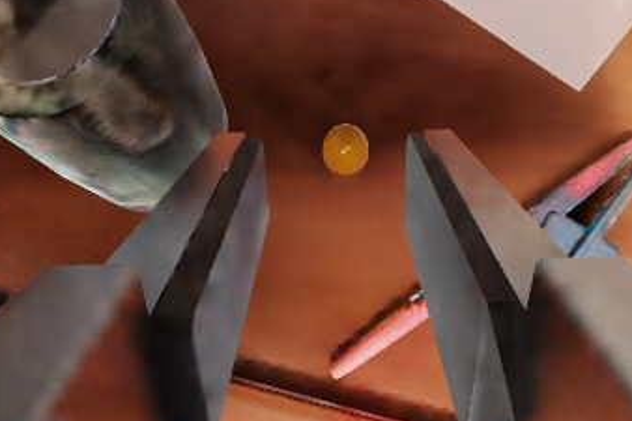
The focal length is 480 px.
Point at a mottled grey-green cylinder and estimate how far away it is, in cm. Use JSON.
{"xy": [137, 115], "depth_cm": 7.4}
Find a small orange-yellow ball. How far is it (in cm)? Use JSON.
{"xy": [352, 148], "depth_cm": 10.5}
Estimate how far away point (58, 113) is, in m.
0.065
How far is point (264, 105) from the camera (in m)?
0.120
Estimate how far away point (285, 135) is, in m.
0.118
